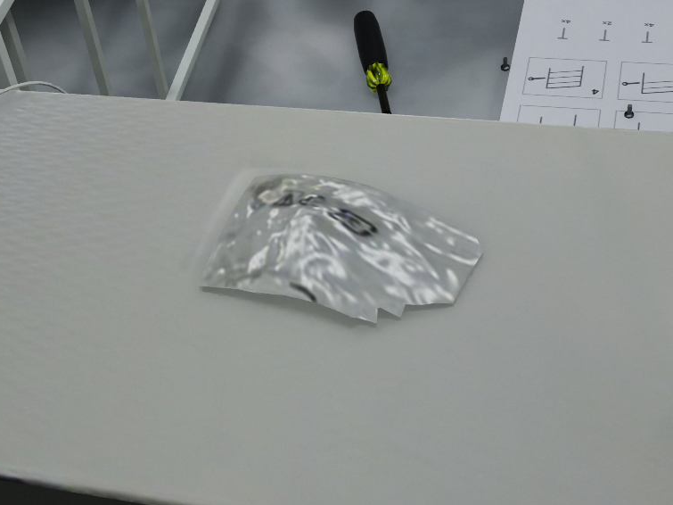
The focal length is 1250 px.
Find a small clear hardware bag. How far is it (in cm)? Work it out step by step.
Pixel: (369, 257)
Edges: (226, 223), (468, 274)
Apparent size = sqrt((468 - 226)^2 + (274 - 223)^2) = 247 px
Actual size ≈ 14.4 cm
Distance from the camera = focal length * actual size / apparent size = 1250 * 14.4 / 247 = 72.9 cm
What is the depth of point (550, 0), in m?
1.362
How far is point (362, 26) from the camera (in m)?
1.340
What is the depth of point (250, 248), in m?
0.711
